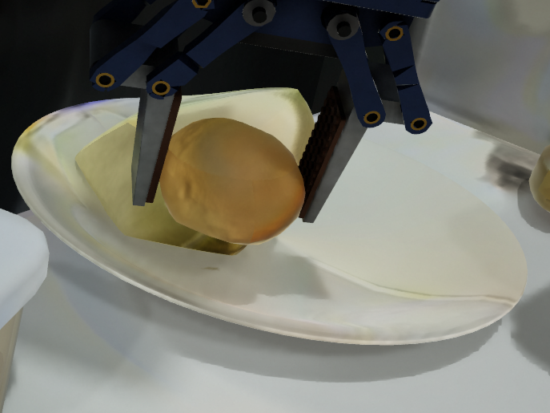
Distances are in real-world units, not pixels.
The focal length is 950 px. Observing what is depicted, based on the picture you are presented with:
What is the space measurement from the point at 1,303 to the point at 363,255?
0.818 ft

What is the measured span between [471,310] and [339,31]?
0.521ft

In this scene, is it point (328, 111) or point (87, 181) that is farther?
point (87, 181)

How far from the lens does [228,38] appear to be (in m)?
0.305

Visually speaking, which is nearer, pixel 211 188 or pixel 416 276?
pixel 211 188

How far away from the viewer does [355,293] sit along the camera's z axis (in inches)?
17.37

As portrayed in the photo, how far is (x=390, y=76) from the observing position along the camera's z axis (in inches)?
13.81

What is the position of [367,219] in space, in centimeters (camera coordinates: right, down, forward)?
(5.1, 0.7, 51.9)

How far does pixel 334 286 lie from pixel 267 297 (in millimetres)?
38

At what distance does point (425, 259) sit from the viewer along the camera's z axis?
482 millimetres

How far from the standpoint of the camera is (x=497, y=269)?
1.496 ft

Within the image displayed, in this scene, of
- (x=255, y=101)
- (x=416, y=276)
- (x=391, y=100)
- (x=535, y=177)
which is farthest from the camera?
(x=535, y=177)

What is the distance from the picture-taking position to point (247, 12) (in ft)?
0.976

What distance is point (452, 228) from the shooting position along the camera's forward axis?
0.505 metres

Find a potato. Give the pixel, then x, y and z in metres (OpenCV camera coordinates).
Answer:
(214,174), at (-0.022, -0.012, 0.346)

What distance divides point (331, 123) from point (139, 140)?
2.79 inches

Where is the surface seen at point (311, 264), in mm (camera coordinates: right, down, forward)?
(18, 28, 458)

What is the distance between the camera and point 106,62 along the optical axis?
0.306 meters
